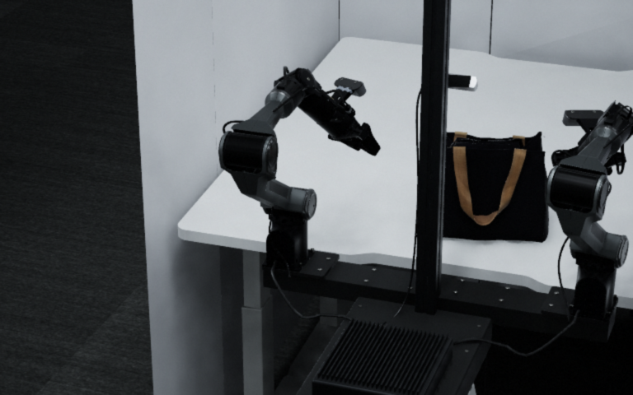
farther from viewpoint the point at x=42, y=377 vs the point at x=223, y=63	the point at x=42, y=377
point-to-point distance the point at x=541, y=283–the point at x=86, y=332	1.68 m
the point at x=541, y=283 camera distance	3.32 m
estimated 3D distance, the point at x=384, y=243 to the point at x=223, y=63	0.59 m
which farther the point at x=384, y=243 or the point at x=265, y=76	the point at x=265, y=76
